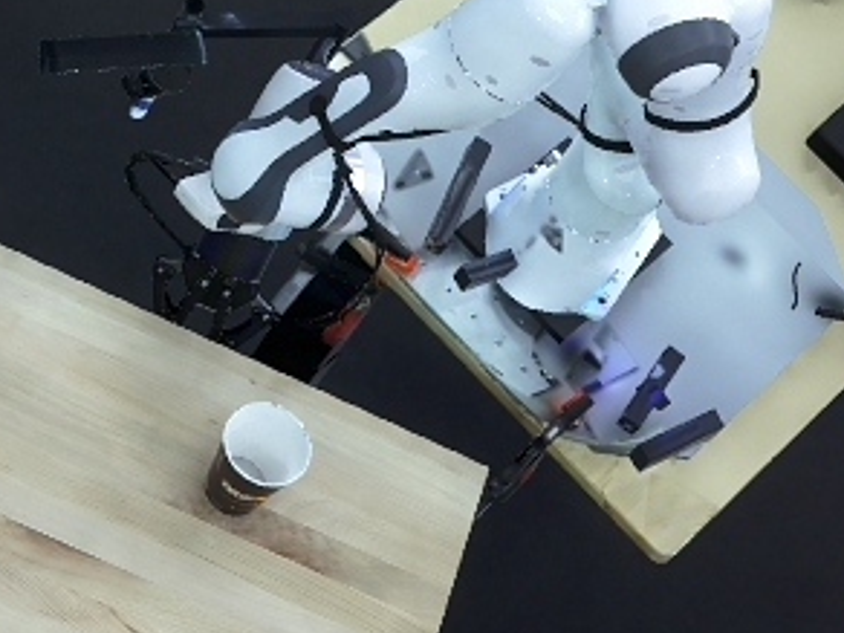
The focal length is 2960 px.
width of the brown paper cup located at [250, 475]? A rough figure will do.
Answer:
0.1m
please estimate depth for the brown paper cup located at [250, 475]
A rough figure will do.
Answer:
3.0m
